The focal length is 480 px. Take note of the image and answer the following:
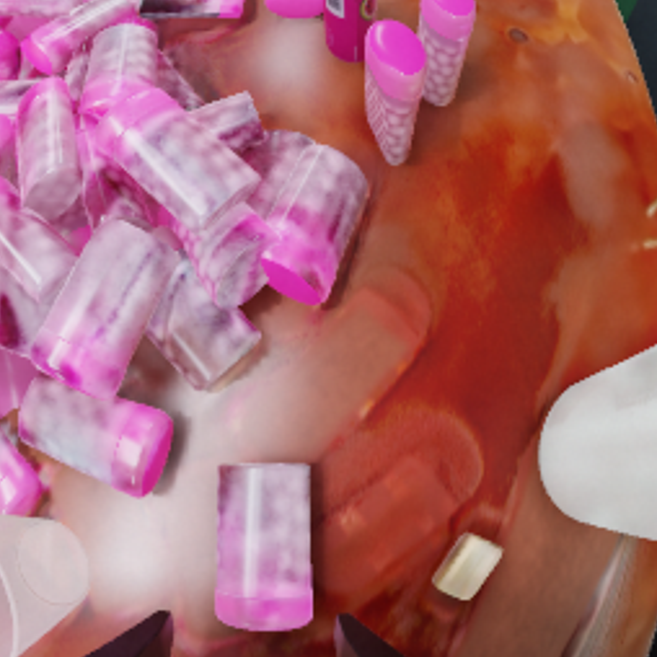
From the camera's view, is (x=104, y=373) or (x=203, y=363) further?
(x=203, y=363)

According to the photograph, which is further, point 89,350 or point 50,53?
point 50,53

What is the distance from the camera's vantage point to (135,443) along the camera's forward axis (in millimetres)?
167

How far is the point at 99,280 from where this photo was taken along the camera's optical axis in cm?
15.5

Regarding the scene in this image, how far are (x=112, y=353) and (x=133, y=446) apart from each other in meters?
0.037

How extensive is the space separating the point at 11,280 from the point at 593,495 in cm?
21.8

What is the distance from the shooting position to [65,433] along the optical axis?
16.8 centimetres

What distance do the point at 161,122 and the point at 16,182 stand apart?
8.8 centimetres

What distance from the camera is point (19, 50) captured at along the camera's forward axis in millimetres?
192

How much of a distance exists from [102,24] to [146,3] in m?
0.034

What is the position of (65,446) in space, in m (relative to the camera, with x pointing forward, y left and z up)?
(0.168, 0.103, -0.049)

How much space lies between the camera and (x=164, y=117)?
0.163 meters

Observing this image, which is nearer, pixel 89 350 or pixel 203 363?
pixel 89 350

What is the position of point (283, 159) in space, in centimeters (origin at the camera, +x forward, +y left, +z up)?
(19.7, 1.9, 7.3)

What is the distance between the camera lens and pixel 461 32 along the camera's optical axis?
0.576 feet

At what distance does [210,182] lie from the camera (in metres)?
0.162

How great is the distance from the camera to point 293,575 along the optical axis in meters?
0.158
